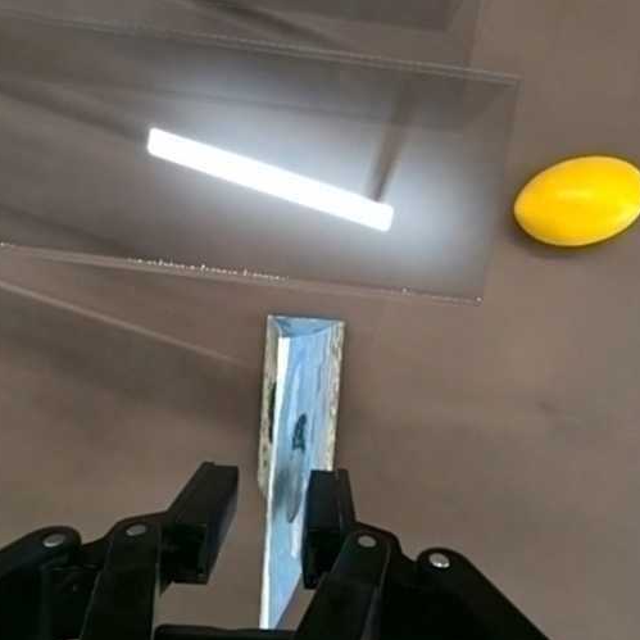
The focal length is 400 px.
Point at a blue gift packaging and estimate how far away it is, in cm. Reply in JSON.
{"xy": [311, 420], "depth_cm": 19.0}
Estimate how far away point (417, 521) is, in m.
0.315
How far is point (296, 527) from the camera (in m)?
0.187
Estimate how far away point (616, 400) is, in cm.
30.5
